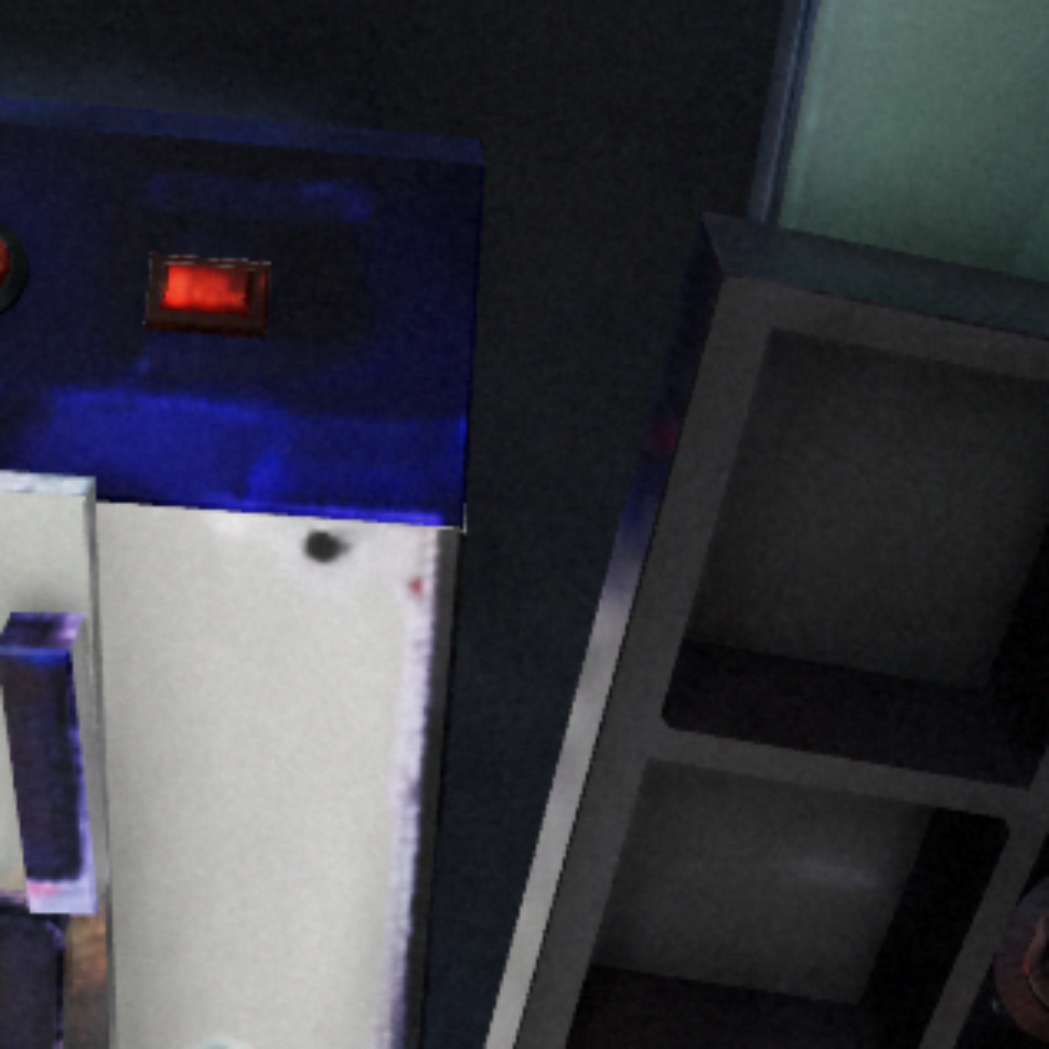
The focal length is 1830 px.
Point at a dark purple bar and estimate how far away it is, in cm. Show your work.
Pixel: (67, 852)
Endpoints: (10, 767), (98, 758)
Span in pixels = √((98 - 10)² + (767 - 758)²) = 88 px
Real span ≈ 1.6 cm
Distance from the camera = focal length × real span / span in pixels = 1830 × 1.6 / 88 = 33.3 cm
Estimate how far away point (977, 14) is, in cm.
24.8
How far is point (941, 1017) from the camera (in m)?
0.307
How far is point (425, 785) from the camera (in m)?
0.395
